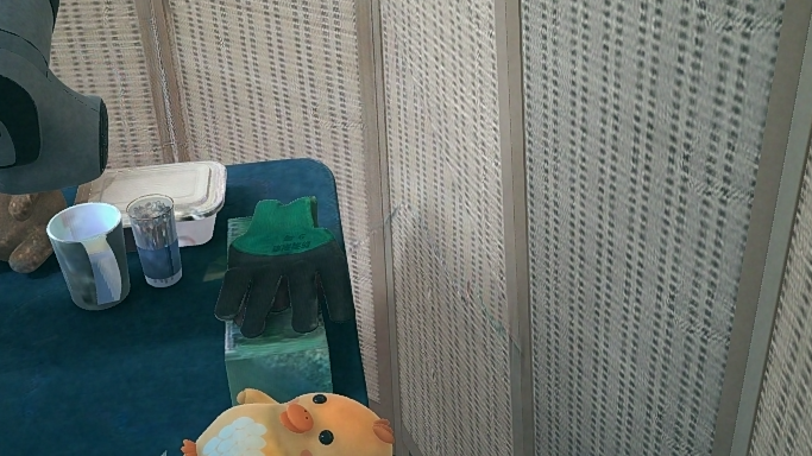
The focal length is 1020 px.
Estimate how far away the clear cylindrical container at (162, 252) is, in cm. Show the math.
Real span ≈ 4.4 cm
Edges: (140, 257), (179, 249)
Apparent span = √((179 - 140)² + (257 - 249)²) = 40 px
Depth = focal length × real span / apparent span = 1020 × 4.4 / 40 = 112.2 cm
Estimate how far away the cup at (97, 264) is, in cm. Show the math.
Real span ≈ 12.0 cm
Edges: (77, 204), (111, 306)
Apparent span = √((111 - 77)² + (306 - 204)²) = 108 px
Depth = focal length × real span / apparent span = 1020 × 12.0 / 108 = 113.3 cm
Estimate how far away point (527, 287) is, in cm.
121.0
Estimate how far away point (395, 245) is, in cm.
167.5
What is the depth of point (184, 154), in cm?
193.4
